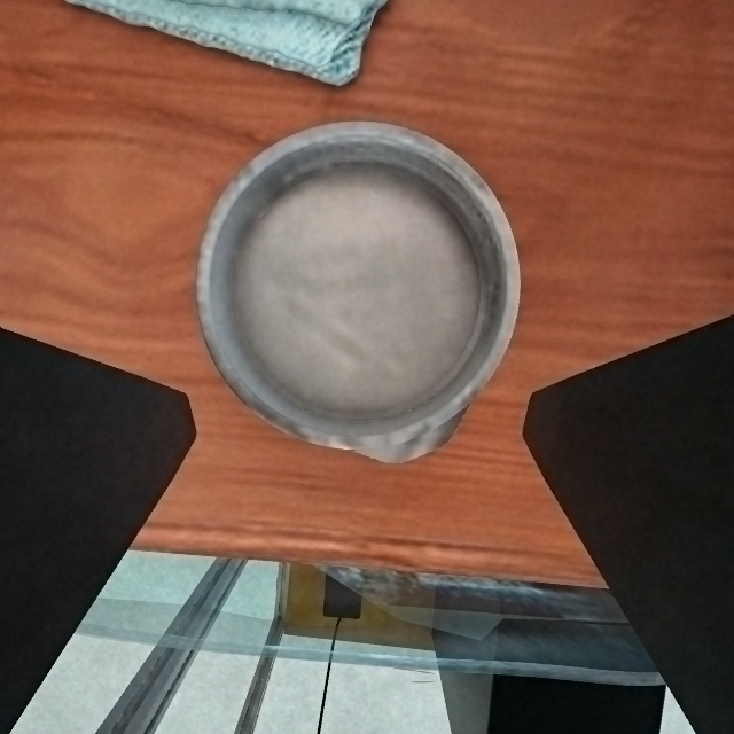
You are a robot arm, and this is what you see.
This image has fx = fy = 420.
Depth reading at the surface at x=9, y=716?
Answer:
About 48 mm.
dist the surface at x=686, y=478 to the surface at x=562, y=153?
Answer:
About 126 mm.
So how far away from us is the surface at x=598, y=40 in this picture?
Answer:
About 135 mm.
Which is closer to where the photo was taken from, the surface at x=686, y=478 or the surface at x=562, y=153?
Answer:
The surface at x=686, y=478.
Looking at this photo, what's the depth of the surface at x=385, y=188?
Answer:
About 95 mm.
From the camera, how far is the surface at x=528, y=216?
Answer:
About 140 mm.
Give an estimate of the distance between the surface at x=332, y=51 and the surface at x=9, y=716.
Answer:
About 165 mm.
